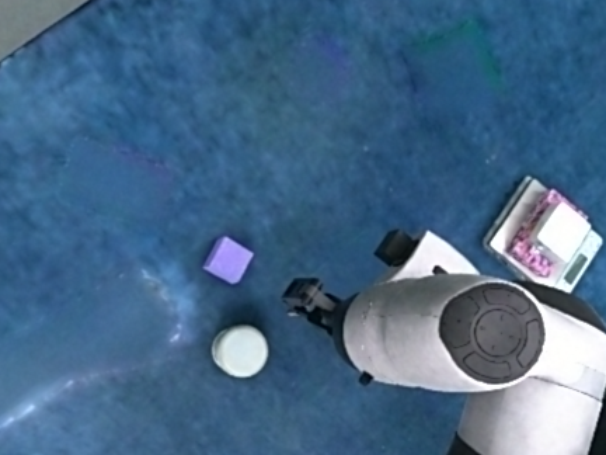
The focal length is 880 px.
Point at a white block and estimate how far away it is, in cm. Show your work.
Location: (561, 228)
Edges: (544, 255), (572, 210)
Size in the image = √((572 − 544)² + (255 − 210)²) = 53 px
True size ≈ 5.9 cm
Depth = focal length × true size / size in the image = 880 × 5.9 / 53 = 98.0 cm
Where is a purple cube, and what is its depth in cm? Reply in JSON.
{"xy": [232, 261], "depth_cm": 94.3}
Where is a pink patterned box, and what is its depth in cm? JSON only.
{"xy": [542, 263], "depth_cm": 103.2}
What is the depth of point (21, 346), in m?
0.924
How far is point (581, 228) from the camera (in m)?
1.013
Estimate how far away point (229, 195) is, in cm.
97.7
